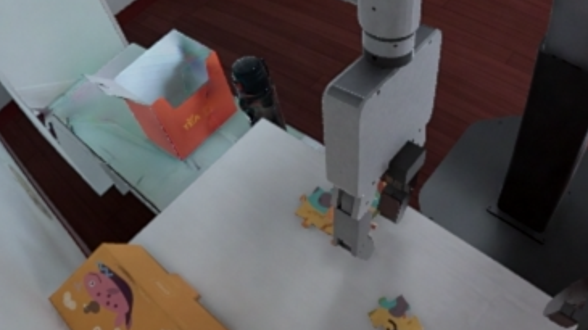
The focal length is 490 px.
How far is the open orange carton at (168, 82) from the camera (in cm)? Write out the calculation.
Actual size ≈ 24.0 cm
Edges: (135, 118), (204, 46)
Size in the image = √((204 − 135)² + (118 − 46)²) = 100 px
Distance = focal length × actual size / size in the image = 490 × 24.0 / 100 = 117.6 cm
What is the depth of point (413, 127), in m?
0.51
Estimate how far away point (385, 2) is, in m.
0.36
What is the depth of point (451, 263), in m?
0.61
